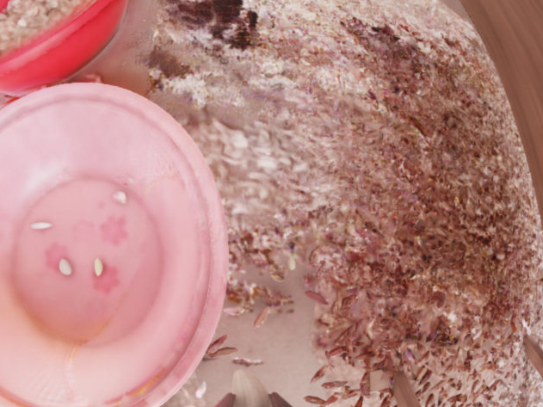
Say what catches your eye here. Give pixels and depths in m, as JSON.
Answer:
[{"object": "pink plastic basin", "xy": [130, 360], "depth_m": 0.286}, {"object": "red plastic basin", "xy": [33, 70], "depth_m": 0.309}]

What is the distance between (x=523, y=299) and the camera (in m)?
0.41

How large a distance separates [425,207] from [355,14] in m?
0.39

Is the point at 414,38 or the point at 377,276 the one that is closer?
the point at 377,276

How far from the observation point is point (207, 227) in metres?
0.26

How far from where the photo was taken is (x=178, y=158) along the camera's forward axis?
27.7 cm

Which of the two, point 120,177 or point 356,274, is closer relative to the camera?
point 120,177

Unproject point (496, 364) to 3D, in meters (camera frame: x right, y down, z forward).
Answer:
(0.385, 0.261, 0.383)

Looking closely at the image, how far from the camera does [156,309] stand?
34.3 centimetres

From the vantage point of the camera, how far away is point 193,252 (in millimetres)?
276

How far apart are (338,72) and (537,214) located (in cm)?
49.9

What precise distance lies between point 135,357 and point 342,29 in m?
0.59

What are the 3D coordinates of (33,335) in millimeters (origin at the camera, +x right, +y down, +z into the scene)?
(-308, 171, 300)

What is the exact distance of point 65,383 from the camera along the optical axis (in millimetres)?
249

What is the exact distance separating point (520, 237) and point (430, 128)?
0.855 ft

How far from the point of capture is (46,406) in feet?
0.67

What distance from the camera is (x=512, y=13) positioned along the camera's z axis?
11.3 cm

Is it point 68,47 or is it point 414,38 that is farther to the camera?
point 414,38
